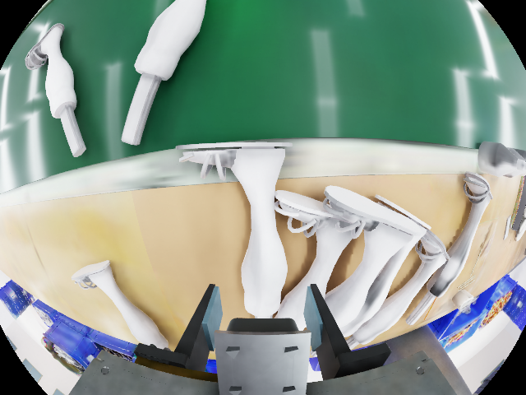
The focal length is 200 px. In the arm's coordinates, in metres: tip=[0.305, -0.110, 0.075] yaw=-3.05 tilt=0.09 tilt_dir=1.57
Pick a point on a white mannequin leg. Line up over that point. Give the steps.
White mannequin leg: at (480, 184)
Spot straight below the gripper: (263, 276)
Error right in the image ≈ 0.260 m
Error up in the image ≈ 0.086 m
Image right, in the arm's axes = (cos(yaw), sin(yaw)) = (cos(-3.05), sin(-3.05)) = (-0.996, -0.091)
Image up, in the arm's axes = (-sin(yaw), cos(yaw)) = (0.091, -0.996)
Move = error right × image right + error up × image up = 0.260 × (-0.996, -0.091) + 0.086 × (0.091, -0.996) = (-0.251, -0.109) m
Target = tip + move = (0.305, -0.110) + (-0.251, -0.109) = (0.054, -0.219) m
Length of the move = √((-0.251)² + (-0.109)²) = 0.274 m
Lined up before moving (within 0.02 m)? 0.274 ≥ 0.02, so no
